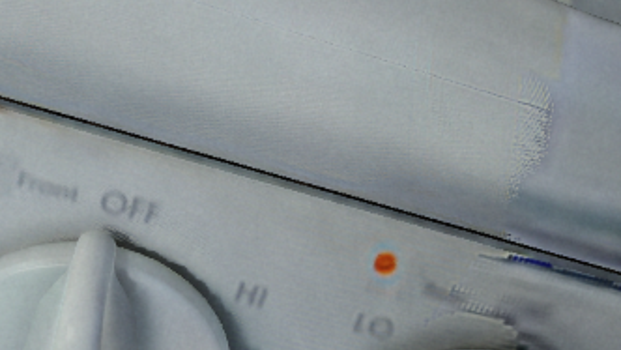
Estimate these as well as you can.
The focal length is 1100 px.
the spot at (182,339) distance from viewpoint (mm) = 179
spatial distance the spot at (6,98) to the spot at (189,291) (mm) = 42
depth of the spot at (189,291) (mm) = 179
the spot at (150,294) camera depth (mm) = 175
